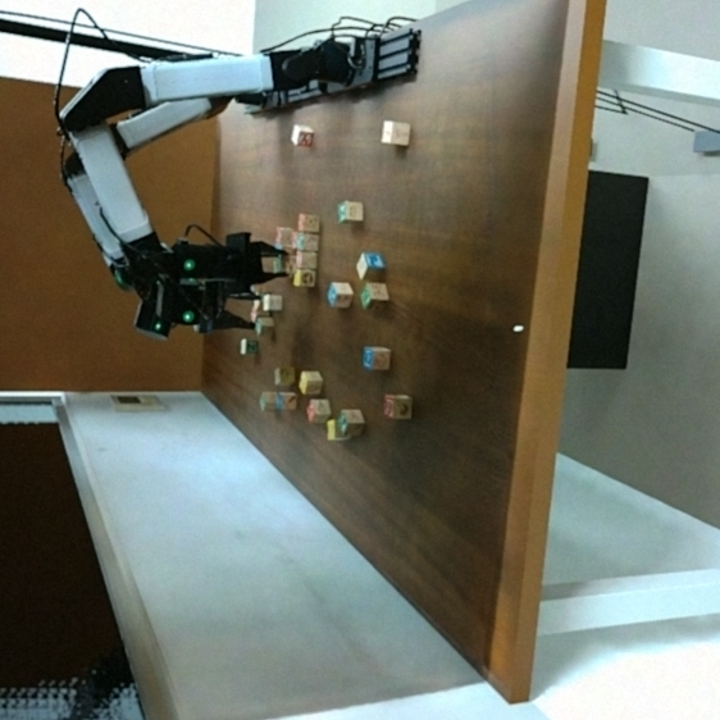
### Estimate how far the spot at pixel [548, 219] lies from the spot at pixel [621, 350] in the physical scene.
1.06 metres

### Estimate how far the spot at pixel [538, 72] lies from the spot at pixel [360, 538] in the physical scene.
0.77 metres

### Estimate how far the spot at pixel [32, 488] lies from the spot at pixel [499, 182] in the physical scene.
1.12 metres

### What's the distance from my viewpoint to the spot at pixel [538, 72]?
0.98 metres

